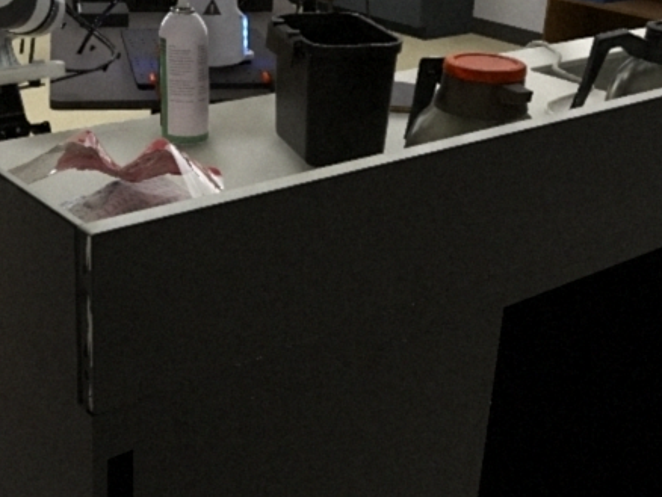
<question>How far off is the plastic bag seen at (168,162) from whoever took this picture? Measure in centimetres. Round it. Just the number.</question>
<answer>112</answer>
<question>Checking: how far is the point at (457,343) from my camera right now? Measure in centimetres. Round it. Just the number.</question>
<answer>111</answer>
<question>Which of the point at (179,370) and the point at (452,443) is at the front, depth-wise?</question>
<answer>point at (179,370)</answer>
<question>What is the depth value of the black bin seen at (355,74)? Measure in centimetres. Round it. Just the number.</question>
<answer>131</answer>
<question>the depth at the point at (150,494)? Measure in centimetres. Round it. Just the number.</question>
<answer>89</answer>
